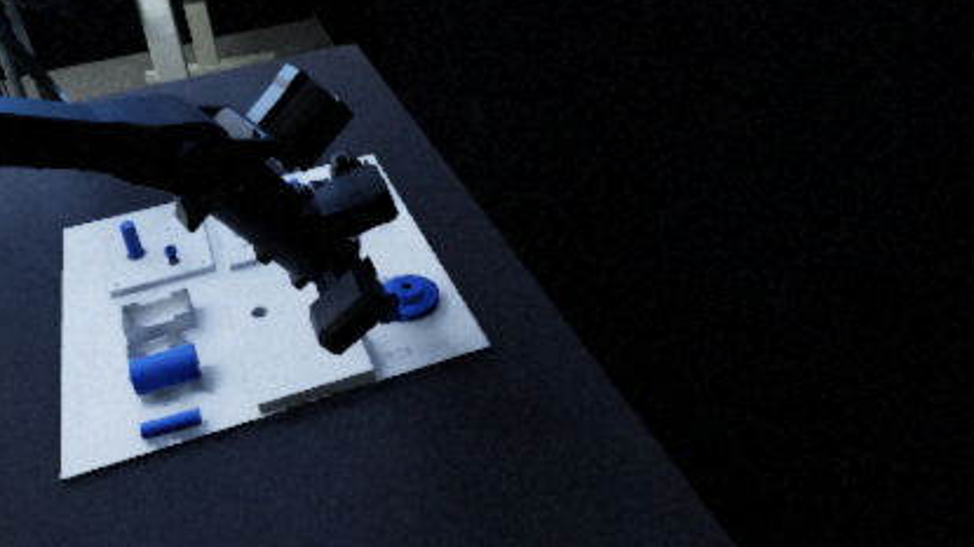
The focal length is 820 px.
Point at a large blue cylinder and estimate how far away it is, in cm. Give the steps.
Pixel: (156, 379)
Opposite edges: (129, 379), (199, 359)
Size in pixels = sqrt((199 - 129)**2 + (379 - 359)**2) = 73 px
Physical size ~ 6.1 cm
Depth = focal length * physical size / size in pixels = 820 * 6.1 / 73 = 68.5 cm
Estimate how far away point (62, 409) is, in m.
0.74
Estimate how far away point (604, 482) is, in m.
0.64
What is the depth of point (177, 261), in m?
0.89
